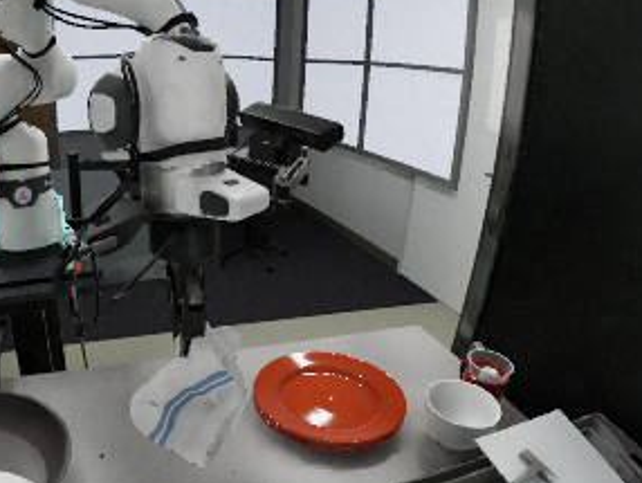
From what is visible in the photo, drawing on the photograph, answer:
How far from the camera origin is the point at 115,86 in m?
0.48

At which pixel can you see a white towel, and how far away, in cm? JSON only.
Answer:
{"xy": [203, 416], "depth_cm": 57.8}

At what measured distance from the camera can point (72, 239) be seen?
0.96 metres

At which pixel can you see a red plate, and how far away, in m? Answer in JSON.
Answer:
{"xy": [358, 407], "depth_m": 0.812}

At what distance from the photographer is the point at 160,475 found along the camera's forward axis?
619 millimetres

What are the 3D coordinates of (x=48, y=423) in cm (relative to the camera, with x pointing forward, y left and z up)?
(62.4, 38.8, -25.6)

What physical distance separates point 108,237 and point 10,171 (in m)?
0.58

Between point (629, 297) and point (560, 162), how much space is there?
0.874 feet

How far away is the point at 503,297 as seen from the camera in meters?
1.02

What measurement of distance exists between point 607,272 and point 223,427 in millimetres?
675

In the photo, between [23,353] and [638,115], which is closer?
[638,115]

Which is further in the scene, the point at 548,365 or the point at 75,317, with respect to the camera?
the point at 548,365

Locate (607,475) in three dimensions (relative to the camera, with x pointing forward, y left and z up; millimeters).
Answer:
(631, -446, -313)

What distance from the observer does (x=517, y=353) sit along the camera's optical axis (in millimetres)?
979

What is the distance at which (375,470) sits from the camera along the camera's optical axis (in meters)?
0.70

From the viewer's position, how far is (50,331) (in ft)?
6.09

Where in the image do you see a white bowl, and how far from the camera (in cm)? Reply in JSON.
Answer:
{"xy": [472, 412], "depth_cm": 81.8}

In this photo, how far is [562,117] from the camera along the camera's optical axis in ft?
2.83

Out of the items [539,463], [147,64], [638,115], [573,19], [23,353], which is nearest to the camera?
[147,64]

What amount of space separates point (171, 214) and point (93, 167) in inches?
27.16
